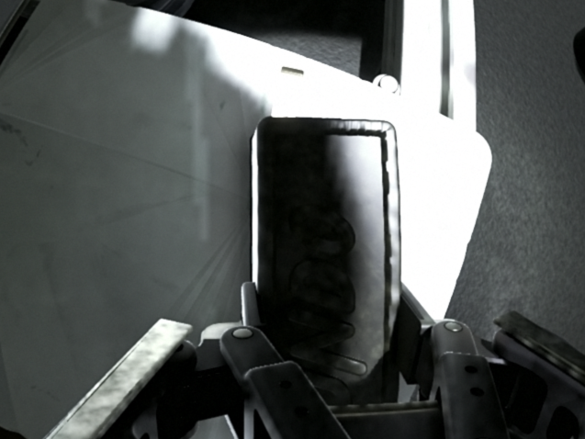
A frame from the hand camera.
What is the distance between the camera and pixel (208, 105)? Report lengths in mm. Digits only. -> 186
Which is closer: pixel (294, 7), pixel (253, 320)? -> pixel (253, 320)
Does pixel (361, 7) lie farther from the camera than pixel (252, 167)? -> yes
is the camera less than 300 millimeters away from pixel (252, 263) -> yes
